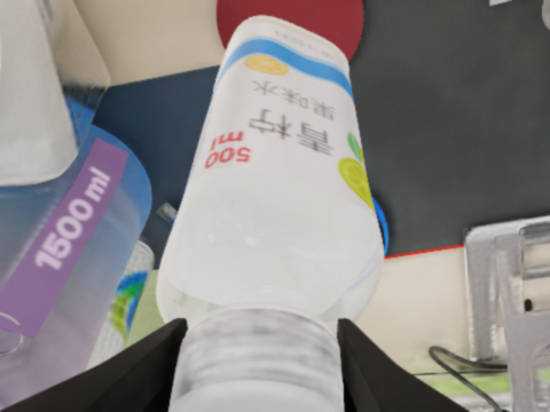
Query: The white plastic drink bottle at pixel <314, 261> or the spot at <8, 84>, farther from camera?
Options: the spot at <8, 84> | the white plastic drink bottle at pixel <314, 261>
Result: the spot at <8, 84>
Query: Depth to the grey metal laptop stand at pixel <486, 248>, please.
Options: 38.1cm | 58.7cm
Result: 38.1cm
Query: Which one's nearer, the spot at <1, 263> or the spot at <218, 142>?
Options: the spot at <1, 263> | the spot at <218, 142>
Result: the spot at <218, 142>
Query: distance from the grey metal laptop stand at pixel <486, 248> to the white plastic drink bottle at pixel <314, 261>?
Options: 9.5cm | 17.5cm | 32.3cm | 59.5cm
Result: 32.3cm
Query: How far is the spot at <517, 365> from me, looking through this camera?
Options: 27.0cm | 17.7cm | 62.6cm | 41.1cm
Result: 41.1cm
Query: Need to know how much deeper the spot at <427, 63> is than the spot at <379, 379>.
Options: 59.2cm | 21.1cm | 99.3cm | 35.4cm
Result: 21.1cm
